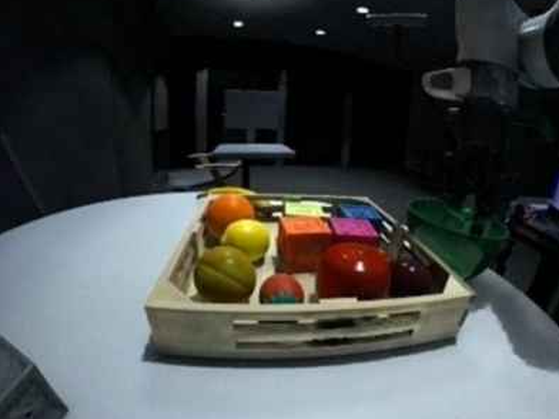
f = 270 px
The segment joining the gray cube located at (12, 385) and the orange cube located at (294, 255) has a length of 293 millimeters.
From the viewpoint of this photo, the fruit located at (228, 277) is 223 millimeters away.
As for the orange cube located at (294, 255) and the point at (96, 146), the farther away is the point at (96, 146).
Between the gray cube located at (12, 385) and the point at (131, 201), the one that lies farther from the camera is the point at (131, 201).
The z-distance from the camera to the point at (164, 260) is 333 millimeters.
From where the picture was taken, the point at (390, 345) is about 200 millimeters away.
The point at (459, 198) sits 327 millimeters from the camera.
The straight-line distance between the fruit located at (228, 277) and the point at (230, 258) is 17 millimeters.
